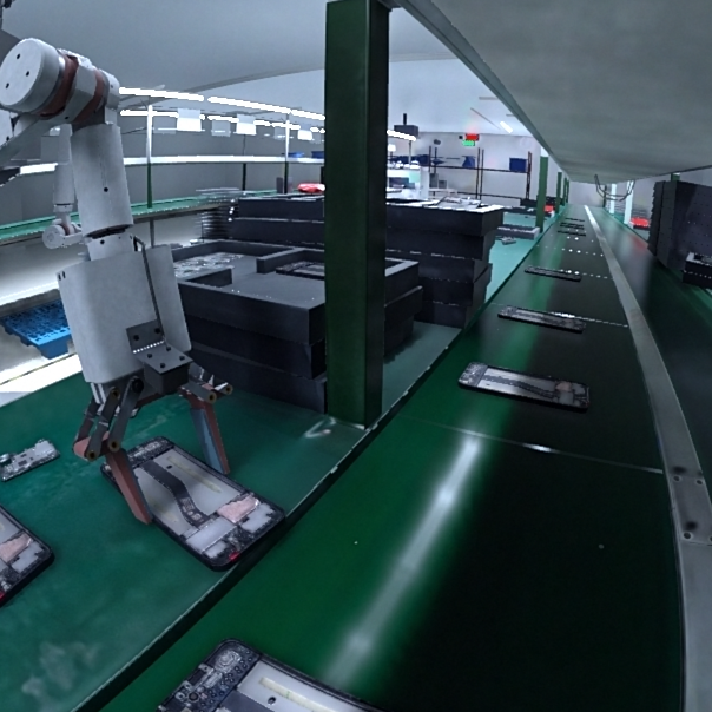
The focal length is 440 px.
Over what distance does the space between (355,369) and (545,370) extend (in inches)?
12.86

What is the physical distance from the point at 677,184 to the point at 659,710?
1.719 m

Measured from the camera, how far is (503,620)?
0.244 meters

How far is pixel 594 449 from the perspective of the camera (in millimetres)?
415

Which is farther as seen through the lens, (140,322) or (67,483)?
(67,483)

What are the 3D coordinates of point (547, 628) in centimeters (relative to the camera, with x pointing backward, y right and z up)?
(-23.3, 12.1, -18.0)

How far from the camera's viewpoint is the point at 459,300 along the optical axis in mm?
701

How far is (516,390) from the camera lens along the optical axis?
535 millimetres

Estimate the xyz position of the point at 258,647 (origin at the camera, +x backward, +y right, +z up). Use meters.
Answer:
(-0.228, -0.060, -0.179)

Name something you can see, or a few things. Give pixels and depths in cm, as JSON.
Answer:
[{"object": "stacked tray", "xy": [457, 245], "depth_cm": 67.1}]

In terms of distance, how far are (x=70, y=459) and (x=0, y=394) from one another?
1153mm

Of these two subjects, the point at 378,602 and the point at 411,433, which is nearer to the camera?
the point at 378,602

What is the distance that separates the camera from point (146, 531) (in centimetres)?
29.4

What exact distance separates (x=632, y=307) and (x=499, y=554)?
2.741 ft

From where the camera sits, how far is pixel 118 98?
25.7 centimetres

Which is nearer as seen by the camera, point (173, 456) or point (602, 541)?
point (602, 541)

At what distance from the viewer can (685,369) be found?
58.6cm

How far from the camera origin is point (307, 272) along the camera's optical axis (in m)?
0.656
